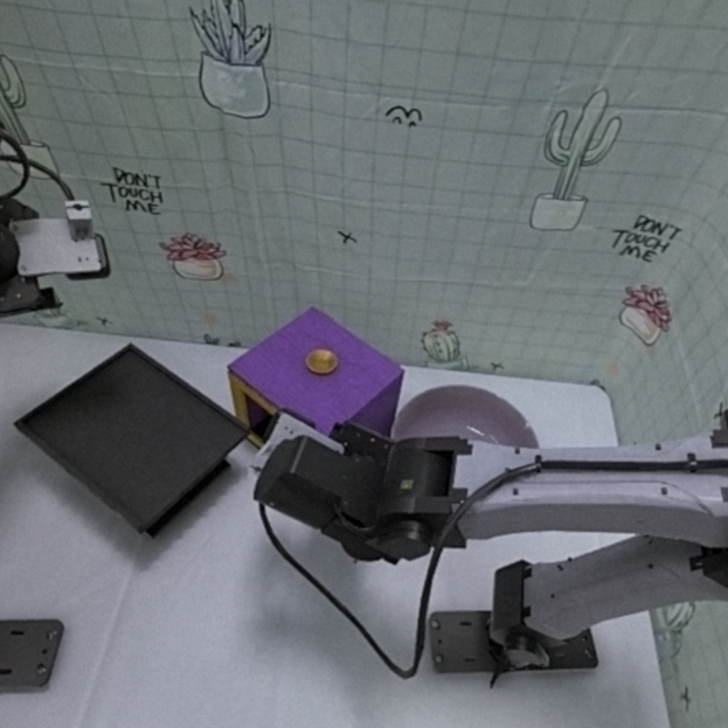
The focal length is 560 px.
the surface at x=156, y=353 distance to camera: 93.0cm.
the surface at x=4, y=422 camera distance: 82.6cm.
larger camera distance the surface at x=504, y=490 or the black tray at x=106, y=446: The black tray at x=106, y=446.
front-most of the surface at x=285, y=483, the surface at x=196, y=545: The surface at x=285, y=483.
